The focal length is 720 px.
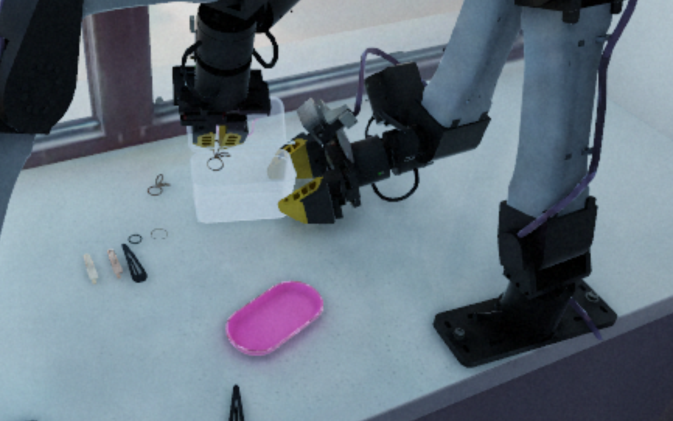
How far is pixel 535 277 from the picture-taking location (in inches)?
29.43

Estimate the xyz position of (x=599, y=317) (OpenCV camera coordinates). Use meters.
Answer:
(0.285, 0.119, 0.839)

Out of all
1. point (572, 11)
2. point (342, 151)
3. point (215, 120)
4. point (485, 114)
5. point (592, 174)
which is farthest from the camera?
point (342, 151)

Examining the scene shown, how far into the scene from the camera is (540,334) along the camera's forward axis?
31.28 inches

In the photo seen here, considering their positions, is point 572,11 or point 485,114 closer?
point 572,11

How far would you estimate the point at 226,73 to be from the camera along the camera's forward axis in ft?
2.35

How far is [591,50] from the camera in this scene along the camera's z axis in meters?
0.67

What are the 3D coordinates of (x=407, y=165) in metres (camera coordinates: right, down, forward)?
(0.086, -0.055, 0.911)

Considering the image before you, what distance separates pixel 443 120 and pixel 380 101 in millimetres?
122

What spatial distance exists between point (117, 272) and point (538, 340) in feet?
1.51

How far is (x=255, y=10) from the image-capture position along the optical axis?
661mm

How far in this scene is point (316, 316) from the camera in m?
0.78

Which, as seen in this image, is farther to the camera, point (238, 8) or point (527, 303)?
point (527, 303)

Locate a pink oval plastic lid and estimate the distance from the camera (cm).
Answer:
(297, 302), 80.3 cm

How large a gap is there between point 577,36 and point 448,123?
7.24 inches

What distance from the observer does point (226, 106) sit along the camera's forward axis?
29.53 inches

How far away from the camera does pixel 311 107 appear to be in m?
0.86

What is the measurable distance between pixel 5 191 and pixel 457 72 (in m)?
0.48
